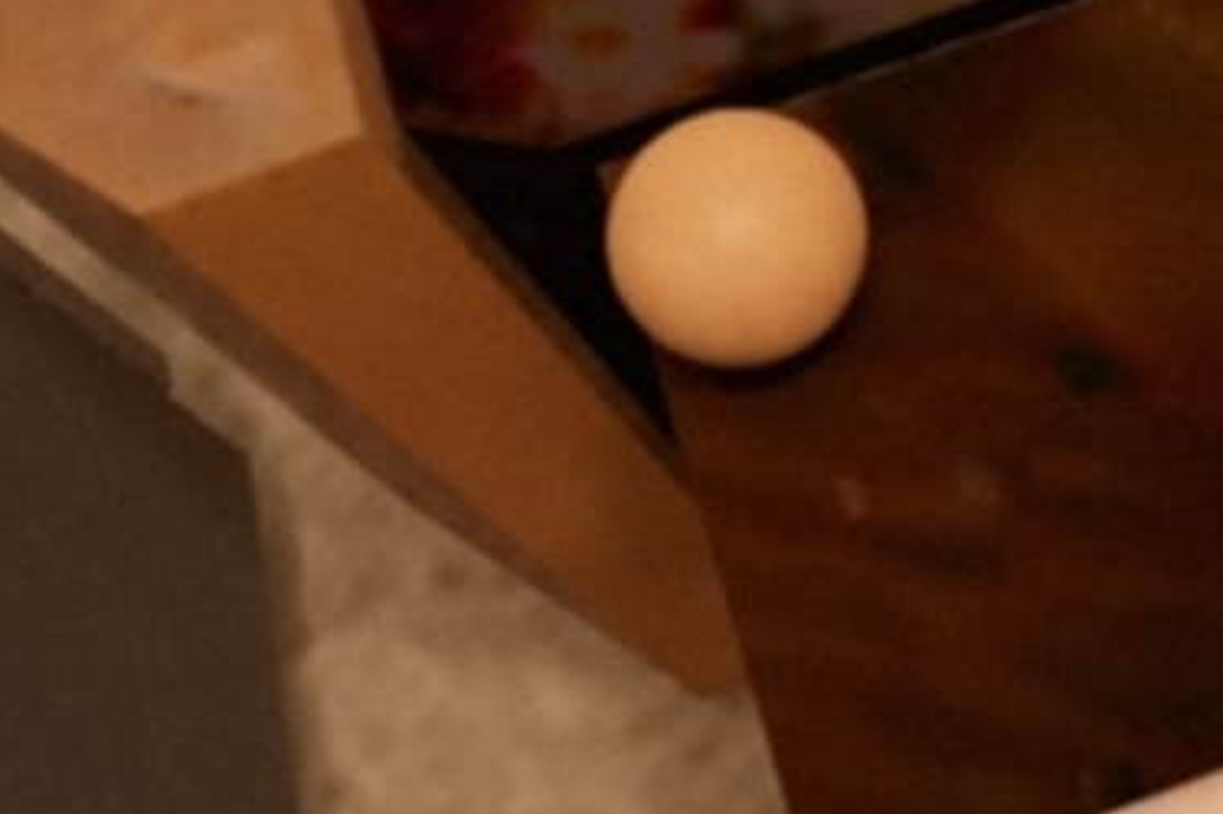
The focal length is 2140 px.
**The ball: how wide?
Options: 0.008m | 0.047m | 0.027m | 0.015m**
0.047m

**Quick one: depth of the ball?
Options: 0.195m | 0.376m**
0.376m

